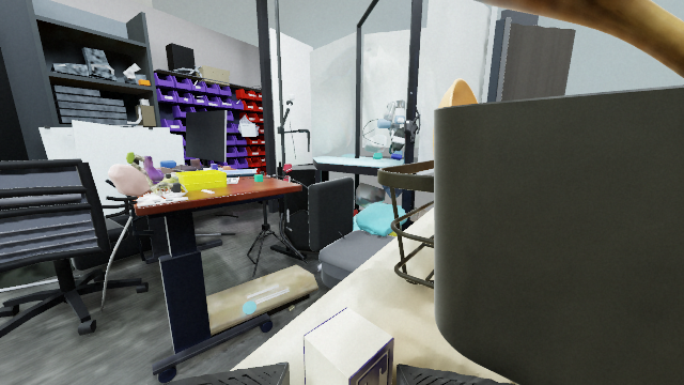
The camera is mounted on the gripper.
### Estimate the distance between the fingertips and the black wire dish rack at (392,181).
9.7 cm from the fingertips.

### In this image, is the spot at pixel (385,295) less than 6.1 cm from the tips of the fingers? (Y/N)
N

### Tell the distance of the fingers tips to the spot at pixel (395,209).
I estimate 11.8 cm.

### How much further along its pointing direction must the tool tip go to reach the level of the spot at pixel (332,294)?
Around 8.0 cm forward.

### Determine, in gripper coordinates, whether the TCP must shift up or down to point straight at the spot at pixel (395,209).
You'd move up.

